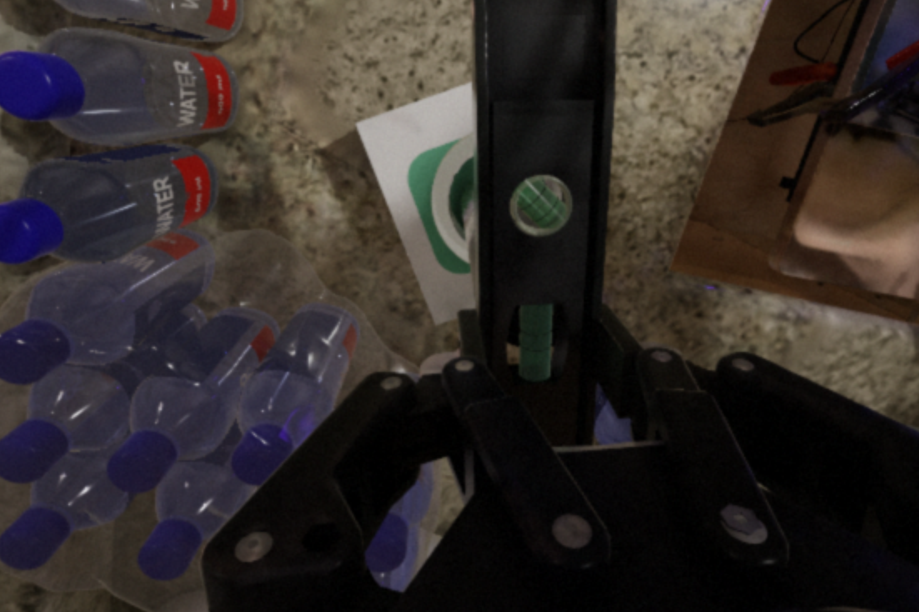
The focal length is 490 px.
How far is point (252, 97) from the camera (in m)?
0.395
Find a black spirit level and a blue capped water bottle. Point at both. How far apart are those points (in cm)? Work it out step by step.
Black spirit level: pixel (562, 60), depth ≈ 14.0 cm
Blue capped water bottle: pixel (130, 102), depth ≈ 26.4 cm
Gap across the image ≈ 20.9 cm
Depth gap = 26.4 - 14.0 = 12.4 cm
Total distance = sqrt(gap across the image^2 + depth gap^2) = sqrt(20.9^2 + 12.4^2) = 24.3 cm
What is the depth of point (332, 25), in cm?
38.3
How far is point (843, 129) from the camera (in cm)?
47.3
